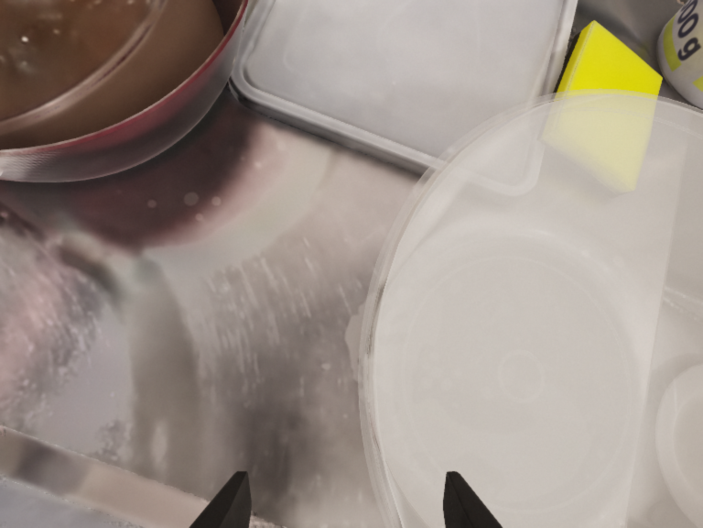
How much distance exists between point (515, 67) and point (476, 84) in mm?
41

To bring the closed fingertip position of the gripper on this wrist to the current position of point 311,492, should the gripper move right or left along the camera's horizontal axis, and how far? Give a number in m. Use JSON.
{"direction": "left", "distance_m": 0.022}

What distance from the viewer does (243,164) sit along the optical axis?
0.299m

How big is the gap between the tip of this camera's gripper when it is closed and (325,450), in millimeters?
154

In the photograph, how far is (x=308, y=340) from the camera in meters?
0.280

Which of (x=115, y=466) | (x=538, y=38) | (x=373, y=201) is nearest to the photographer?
(x=115, y=466)

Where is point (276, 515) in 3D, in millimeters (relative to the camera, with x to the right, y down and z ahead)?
(-43, 144, 254)

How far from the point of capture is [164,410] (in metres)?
0.256

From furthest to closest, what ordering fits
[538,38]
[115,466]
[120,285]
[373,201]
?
[538,38] > [373,201] > [120,285] > [115,466]

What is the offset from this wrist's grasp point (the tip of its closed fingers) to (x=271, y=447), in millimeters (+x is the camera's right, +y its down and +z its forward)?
(-46, 47, 139)

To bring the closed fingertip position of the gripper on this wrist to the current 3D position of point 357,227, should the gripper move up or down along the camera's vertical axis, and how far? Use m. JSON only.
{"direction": "up", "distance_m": 0.087}

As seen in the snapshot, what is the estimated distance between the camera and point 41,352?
251mm

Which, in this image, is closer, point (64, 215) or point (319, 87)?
point (64, 215)

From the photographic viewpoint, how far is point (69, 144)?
20.2cm

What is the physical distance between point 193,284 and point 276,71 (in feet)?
0.524

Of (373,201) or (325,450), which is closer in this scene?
(325,450)

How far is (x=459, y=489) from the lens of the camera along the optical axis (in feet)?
0.357

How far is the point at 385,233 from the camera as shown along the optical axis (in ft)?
1.006

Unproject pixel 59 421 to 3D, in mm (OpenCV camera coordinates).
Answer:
(-162, 87, 245)

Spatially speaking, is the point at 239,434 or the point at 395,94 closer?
the point at 239,434

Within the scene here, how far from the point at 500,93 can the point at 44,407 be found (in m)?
0.369

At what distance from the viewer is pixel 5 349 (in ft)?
0.814

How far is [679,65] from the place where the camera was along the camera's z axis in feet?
1.216

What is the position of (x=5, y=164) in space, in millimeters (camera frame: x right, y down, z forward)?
(-164, -47, 210)

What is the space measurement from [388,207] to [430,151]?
0.052 m

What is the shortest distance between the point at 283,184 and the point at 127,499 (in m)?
0.205

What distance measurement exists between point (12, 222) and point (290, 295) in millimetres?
171
